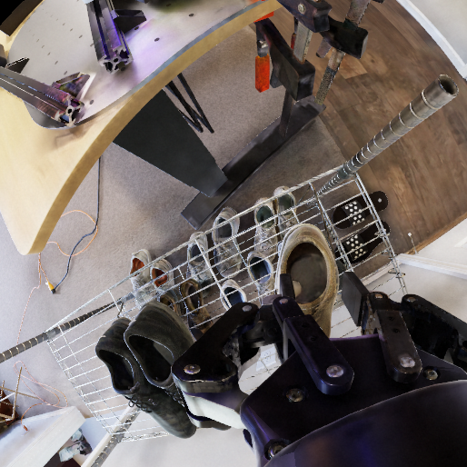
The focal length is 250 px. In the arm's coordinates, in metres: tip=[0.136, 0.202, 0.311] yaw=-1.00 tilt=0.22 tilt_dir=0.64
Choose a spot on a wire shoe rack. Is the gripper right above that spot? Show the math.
Wire shoe rack: at (432, 96)
Where the gripper would land: (290, 256)
Offset right in the image ≈ 0.112 m
Offset up in the image ≈ 0.159 m
Image right, in the arm's axes = (cos(yaw), sin(yaw)) = (cos(-1.00), sin(-1.00)) = (0.540, -0.841)
Image up, in the arm's axes = (-sin(yaw), cos(yaw)) = (0.841, 0.540)
Move = offset right × image right + offset up × image up = 0.112 × (0.540, -0.841) + 0.159 × (0.841, 0.540) = (0.194, -0.008) m
Target = tip + move = (0.136, 0.202) + (0.194, -0.008) = (0.330, 0.194) m
Length of the move = √(0.194² + (-0.008)²) = 0.194 m
Lined up (within 0.02 m)? 0.194 ≥ 0.02, so no
